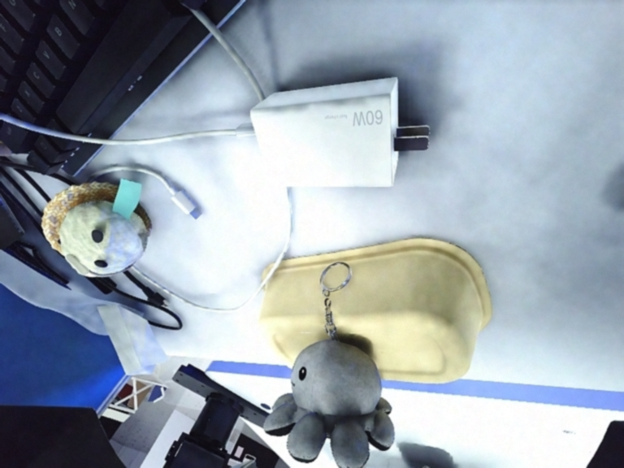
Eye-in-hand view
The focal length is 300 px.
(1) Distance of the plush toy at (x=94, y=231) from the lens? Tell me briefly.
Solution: 21.4 cm or so.
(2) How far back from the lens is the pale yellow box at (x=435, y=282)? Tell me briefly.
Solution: Around 18.3 cm.
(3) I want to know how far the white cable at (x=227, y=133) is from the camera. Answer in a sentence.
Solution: Its depth is about 17.0 cm.
